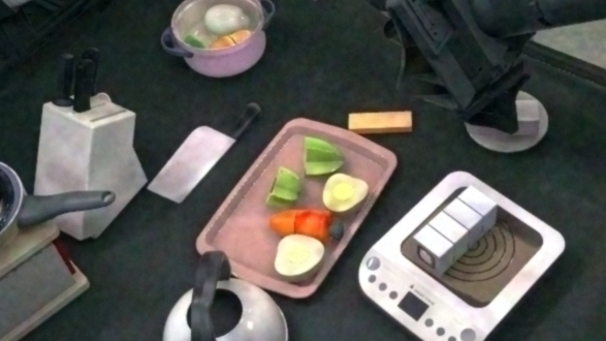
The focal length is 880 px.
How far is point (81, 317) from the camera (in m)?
0.910
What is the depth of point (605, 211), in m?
0.968
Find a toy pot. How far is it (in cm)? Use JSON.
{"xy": [232, 56], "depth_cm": 108.7}
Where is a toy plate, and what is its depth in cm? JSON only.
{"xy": [520, 141], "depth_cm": 102.8}
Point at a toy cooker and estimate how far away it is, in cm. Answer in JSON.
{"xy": [413, 302], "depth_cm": 87.5}
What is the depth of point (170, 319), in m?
0.843
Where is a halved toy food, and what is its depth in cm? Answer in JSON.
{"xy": [346, 196], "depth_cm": 95.2}
